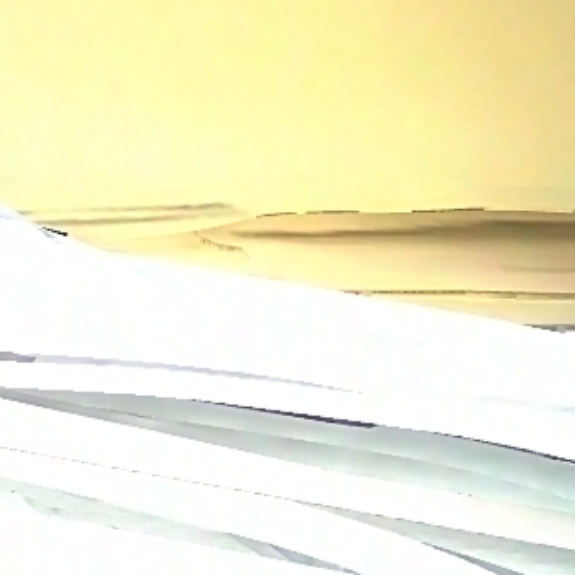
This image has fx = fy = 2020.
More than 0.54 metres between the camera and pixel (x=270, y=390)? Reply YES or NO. NO
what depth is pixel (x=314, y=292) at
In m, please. Roughly 0.422 metres from the viewpoint.
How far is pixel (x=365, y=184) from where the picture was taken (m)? Roughly 0.603 metres from the viewpoint.
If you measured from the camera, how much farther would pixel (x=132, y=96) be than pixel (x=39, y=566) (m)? 0.328 metres, approximately.
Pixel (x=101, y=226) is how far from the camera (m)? The depth is 0.568 metres.
